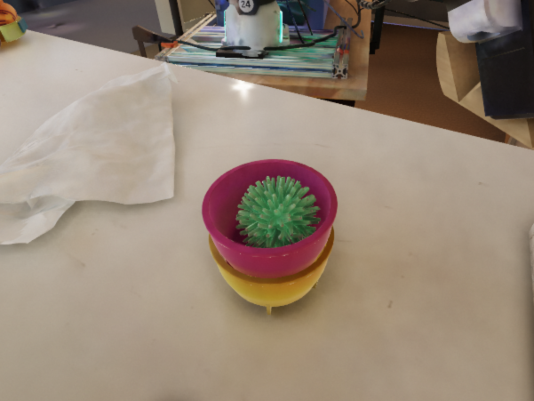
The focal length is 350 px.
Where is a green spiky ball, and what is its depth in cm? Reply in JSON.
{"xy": [268, 229], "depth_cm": 14.9}
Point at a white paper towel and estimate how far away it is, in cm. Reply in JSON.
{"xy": [130, 140], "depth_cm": 27.4}
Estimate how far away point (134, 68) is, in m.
0.430
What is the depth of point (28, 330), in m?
0.165
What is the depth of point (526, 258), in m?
0.190
